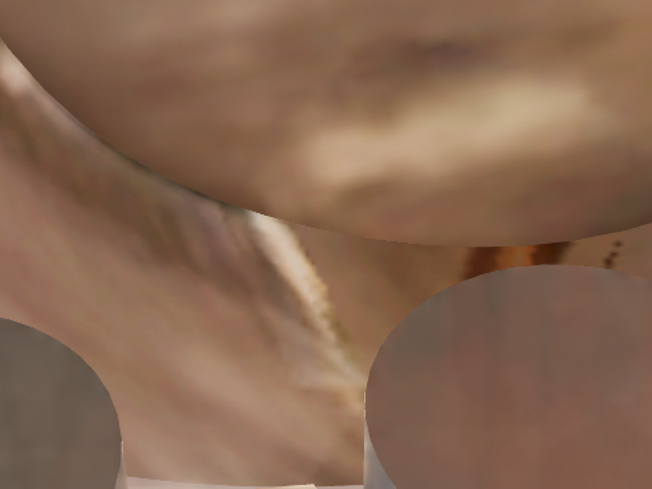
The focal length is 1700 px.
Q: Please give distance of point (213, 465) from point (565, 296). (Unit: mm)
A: 74
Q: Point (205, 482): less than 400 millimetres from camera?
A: yep
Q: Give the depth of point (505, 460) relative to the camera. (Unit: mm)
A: 101
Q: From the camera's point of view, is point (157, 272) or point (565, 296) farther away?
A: point (157, 272)
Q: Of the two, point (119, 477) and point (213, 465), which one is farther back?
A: point (213, 465)
